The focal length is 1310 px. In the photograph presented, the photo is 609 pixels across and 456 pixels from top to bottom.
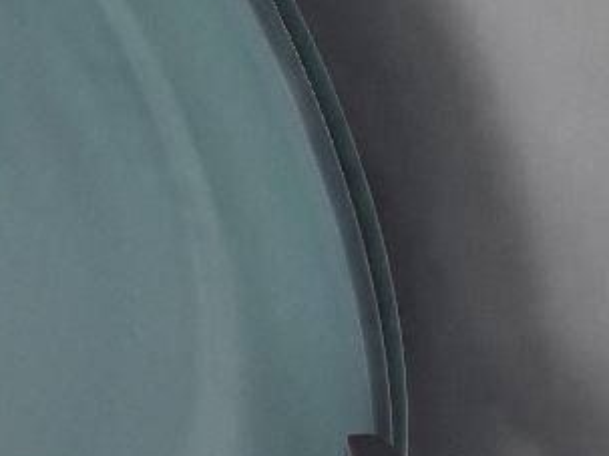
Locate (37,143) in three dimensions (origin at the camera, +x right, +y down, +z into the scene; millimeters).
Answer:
(-29, -9, 142)

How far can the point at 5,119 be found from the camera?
14.2 centimetres

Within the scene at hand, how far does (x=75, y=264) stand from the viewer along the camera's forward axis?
0.149 metres

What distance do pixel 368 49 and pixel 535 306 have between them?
0.101 feet

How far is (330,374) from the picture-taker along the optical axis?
0.401 ft

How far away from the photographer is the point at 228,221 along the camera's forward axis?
0.426 feet

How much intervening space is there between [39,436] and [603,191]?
0.269ft

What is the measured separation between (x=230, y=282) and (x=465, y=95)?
1.20 inches

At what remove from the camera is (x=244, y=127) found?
0.118 m

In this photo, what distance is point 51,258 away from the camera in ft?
0.493

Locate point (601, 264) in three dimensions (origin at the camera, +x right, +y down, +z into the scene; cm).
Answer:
(2.8, 0.3, 12.8)

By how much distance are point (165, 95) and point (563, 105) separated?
1.47 inches

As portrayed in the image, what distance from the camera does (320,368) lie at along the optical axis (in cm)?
12.4

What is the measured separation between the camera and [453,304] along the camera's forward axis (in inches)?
5.48

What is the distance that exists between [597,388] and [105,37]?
0.199 ft

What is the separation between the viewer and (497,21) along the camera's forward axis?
121 mm

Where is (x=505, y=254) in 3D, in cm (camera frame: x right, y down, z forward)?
(2.0, 0.3, 13.3)
